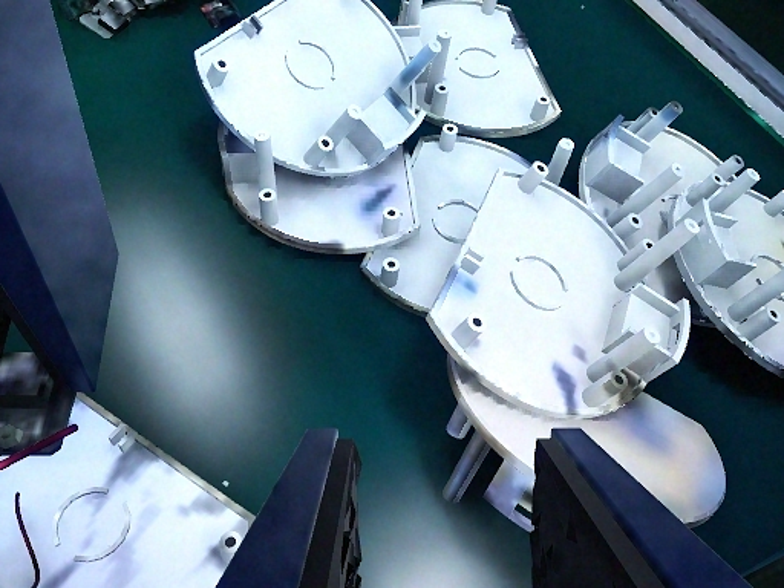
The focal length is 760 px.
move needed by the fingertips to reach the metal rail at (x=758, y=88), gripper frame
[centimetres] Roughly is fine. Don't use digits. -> right by sixteen centimetres; up by ten centimetres; forward by twenty-seven centimetres
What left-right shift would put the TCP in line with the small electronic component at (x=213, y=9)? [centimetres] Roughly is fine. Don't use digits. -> left by eight centimetres
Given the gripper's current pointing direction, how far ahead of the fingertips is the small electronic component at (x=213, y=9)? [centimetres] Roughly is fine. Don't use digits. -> twenty-four centimetres
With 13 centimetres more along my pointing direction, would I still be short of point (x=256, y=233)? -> yes
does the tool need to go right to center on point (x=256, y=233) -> no
